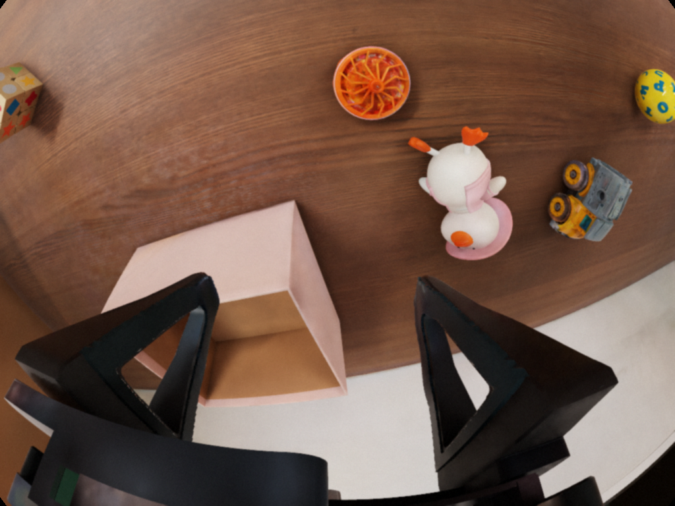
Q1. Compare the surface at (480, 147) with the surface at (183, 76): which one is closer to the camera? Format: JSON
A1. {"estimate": "surface at (183, 76)"}

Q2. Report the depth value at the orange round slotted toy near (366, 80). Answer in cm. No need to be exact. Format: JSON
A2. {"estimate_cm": 16}

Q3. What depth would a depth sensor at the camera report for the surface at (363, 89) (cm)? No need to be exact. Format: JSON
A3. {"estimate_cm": 16}

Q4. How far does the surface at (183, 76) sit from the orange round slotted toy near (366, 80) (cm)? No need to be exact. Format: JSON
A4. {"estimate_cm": 13}

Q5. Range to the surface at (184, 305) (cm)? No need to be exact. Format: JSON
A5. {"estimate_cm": 8}

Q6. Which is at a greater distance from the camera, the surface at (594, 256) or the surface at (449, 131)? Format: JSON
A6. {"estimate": "surface at (594, 256)"}

